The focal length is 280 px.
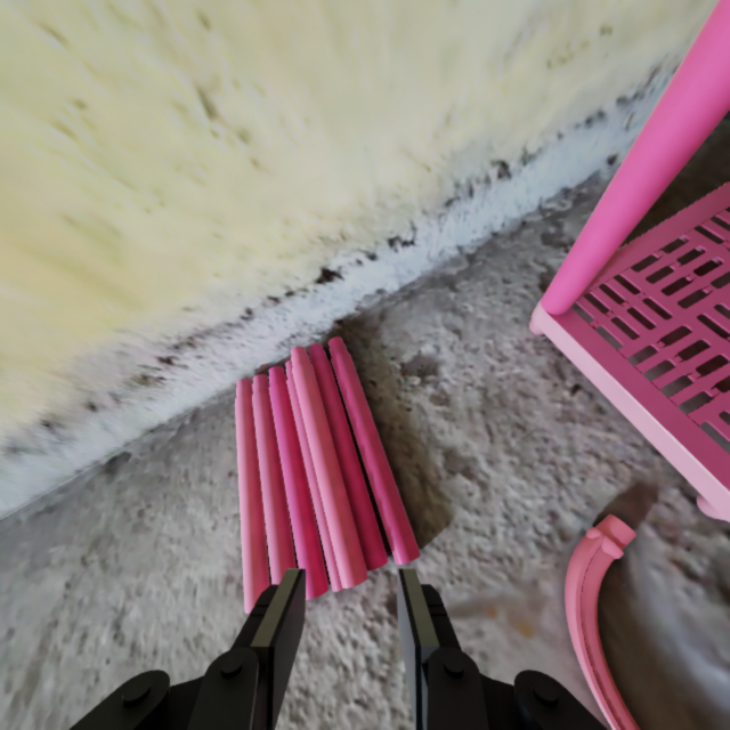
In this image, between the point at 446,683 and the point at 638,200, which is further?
the point at 638,200

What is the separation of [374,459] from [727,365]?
295mm

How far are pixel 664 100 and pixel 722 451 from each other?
233 mm

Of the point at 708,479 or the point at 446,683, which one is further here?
the point at 708,479

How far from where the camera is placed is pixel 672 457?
226mm

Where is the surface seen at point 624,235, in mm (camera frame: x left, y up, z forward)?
(-159, 79, 174)

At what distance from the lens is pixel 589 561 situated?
8.86 inches

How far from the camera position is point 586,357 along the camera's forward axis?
0.251 metres

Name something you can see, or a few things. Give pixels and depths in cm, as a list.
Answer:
- pink tube (379, 468): 28.7 cm
- pink curved handle (595, 671): 20.7 cm

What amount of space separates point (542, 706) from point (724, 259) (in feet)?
1.200

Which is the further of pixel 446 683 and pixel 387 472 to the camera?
pixel 387 472

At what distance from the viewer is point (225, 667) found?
0.220 feet

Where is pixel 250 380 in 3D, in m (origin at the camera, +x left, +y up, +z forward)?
(0.151, -0.020, 0.375)

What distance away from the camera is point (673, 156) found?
129mm

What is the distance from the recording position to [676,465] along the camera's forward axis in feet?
0.743

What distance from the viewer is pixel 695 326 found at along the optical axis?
0.766ft

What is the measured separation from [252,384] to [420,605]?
32.1cm

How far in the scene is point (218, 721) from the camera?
58 millimetres
